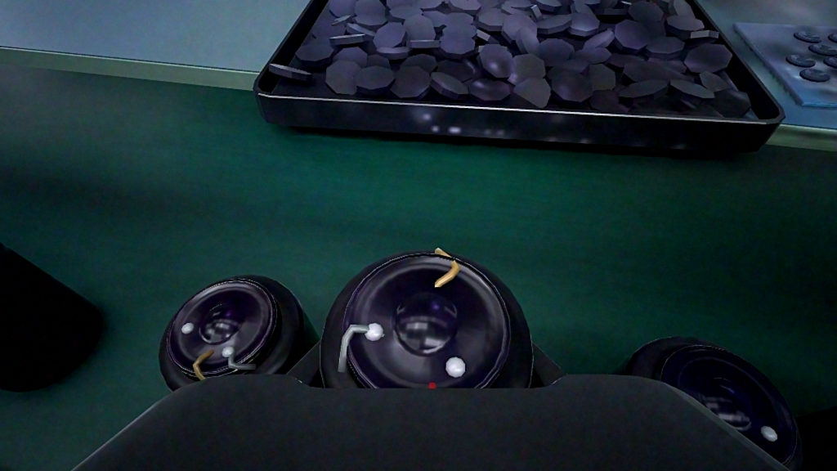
Query: How far is the fingertip position from the black round component @ (202, 316)?
Result: 10.0cm
